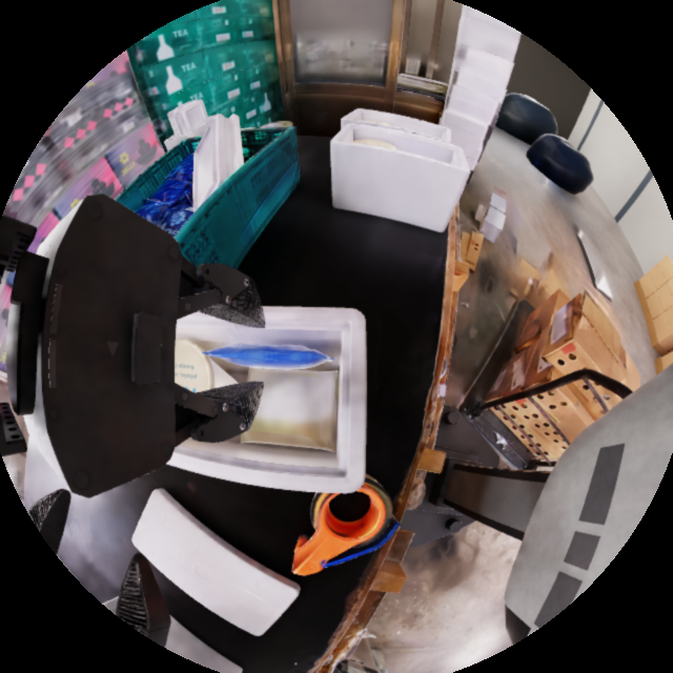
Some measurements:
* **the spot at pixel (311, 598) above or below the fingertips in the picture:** below
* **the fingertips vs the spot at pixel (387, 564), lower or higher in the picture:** higher
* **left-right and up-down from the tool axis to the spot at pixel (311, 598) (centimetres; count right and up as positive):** (1.6, -39.6)
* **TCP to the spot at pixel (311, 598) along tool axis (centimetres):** 6.2
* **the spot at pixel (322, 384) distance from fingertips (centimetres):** 10.4
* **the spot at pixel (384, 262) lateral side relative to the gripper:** right
